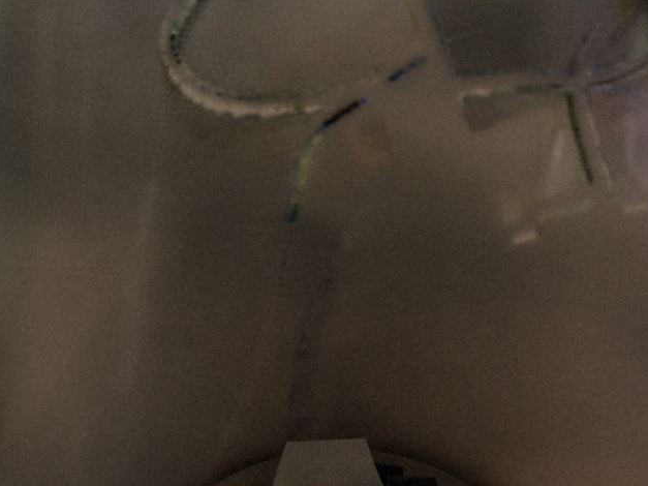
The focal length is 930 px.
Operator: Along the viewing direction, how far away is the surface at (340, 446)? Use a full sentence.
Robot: The camera's distance to the surface at (340, 446) comes out to 271 millimetres.
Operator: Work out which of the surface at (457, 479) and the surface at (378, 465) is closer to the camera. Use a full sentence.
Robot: Between the surface at (378, 465) and the surface at (457, 479), the nearer to the camera turns out to be the surface at (378, 465).
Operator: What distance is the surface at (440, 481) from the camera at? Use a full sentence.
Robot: From the lens, the surface at (440, 481) is about 381 millimetres away.
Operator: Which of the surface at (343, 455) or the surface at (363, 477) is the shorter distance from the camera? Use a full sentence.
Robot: Looking at the surface at (343, 455) and the surface at (363, 477), what sits nearer the lens is the surface at (363, 477).
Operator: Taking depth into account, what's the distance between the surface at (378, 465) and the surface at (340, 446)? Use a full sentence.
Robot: As the crow flies, the surface at (378, 465) to the surface at (340, 446) is 65 millimetres.
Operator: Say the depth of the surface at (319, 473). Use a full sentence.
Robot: In camera coordinates, the surface at (319, 473) has a depth of 225 millimetres.
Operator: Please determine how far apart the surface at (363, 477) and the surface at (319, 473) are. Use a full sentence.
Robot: Measured in 3D, the distance from the surface at (363, 477) to the surface at (319, 473) is 13 millimetres.
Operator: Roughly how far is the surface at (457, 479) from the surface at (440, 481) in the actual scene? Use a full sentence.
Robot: The real-world distance between the surface at (457, 479) and the surface at (440, 481) is approximately 12 millimetres.
